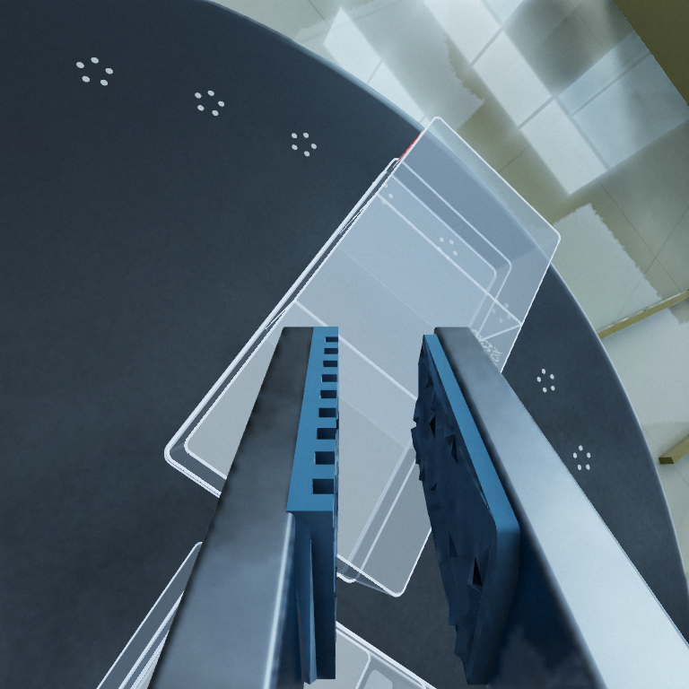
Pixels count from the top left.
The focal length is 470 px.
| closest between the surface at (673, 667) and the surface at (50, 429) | the surface at (673, 667) |
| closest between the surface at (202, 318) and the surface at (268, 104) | the surface at (202, 318) |
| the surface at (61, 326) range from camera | 194 millimetres |
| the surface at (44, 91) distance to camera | 215 millimetres |
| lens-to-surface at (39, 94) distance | 214 millimetres |
